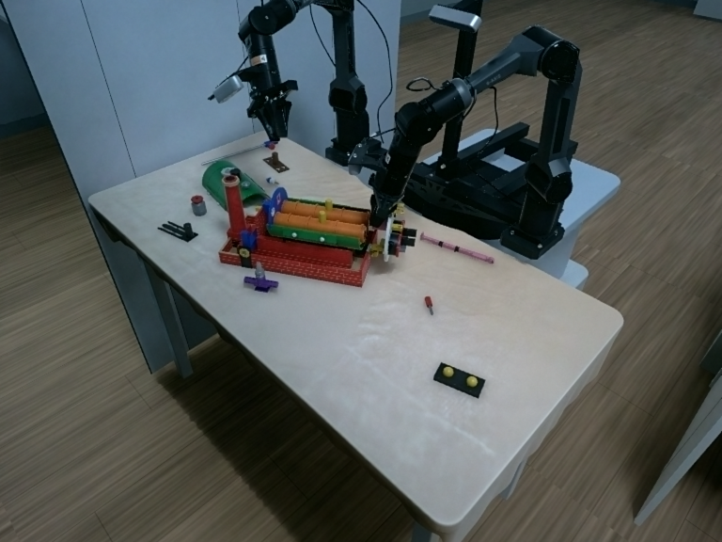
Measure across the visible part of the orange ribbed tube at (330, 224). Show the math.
Real span ≈ 20.3 cm
Opposite edges: (276, 212), (366, 233)
Span in pixels = √((366 - 276)² + (233 - 212)²) = 92 px
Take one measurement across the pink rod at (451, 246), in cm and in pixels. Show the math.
Real span ≈ 18.2 cm
Opposite edges: (420, 235), (494, 262)
Span in pixels = √((494 - 420)² + (262 - 235)²) = 79 px
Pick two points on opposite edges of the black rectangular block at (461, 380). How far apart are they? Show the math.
Real span ≈ 8.4 cm
Opposite edges: (436, 370), (482, 389)
Span in pixels = √((482 - 436)² + (389 - 370)²) = 50 px
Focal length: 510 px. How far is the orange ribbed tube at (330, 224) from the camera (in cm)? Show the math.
Depth = focal length × real span / span in pixels = 510 × 20.3 / 92 = 112.5 cm
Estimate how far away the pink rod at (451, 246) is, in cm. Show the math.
Depth = focal length × real span / span in pixels = 510 × 18.2 / 79 = 117.5 cm
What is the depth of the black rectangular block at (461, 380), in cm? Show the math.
Depth = focal length × real span / span in pixels = 510 × 8.4 / 50 = 85.7 cm
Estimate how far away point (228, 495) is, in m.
1.495
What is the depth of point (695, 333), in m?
2.015
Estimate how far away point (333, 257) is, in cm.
109.1
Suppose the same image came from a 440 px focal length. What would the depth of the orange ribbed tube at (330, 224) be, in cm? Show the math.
Depth = focal length × real span / span in pixels = 440 × 20.3 / 92 = 97.1 cm
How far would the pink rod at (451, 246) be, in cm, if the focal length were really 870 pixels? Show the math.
Depth = focal length × real span / span in pixels = 870 × 18.2 / 79 = 200.4 cm
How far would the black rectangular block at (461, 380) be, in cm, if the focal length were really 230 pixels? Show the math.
Depth = focal length × real span / span in pixels = 230 × 8.4 / 50 = 38.6 cm
